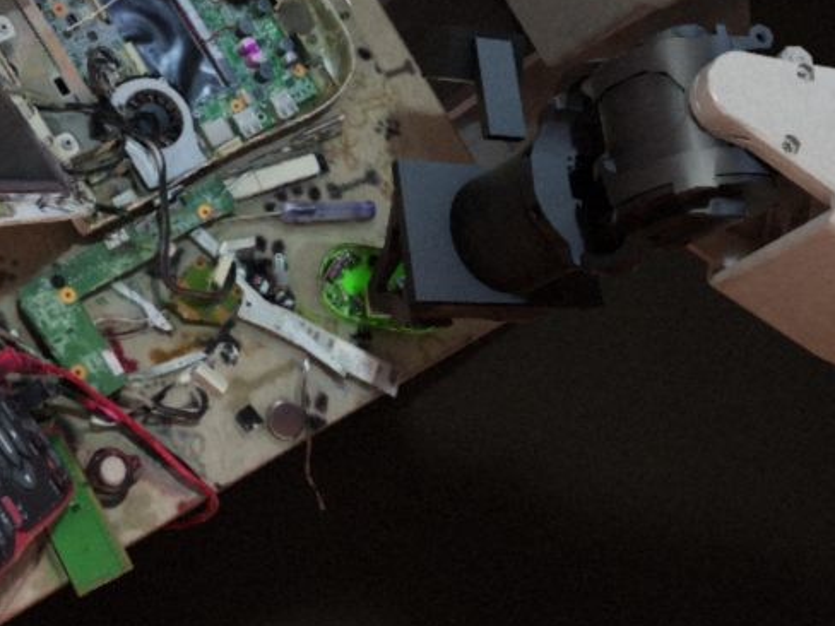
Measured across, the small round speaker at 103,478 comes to 0.9 inches.
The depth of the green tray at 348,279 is 28.5 inches.
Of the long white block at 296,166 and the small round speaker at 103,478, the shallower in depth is the small round speaker.
